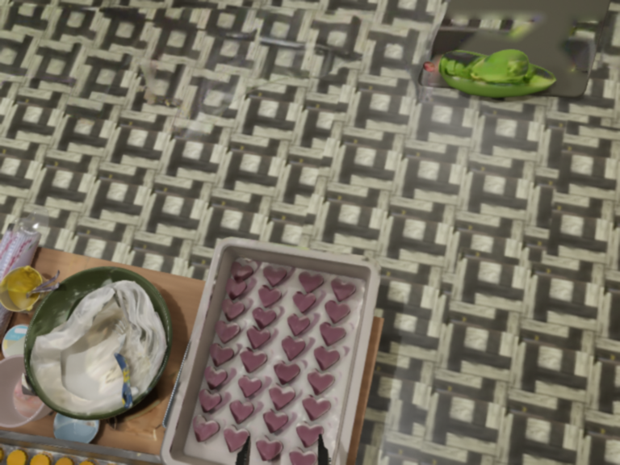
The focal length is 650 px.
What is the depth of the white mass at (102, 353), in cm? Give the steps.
True size ≈ 24.6 cm
Edge pixels: (44, 402), (154, 311)
Size in pixels = √((154 - 44)² + (402 - 311)²) = 143 px
Depth = focal length × true size / size in pixels = 650 × 24.6 / 143 = 111.8 cm
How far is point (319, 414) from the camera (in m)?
1.124
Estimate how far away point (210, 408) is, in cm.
115.0
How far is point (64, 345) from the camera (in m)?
1.133
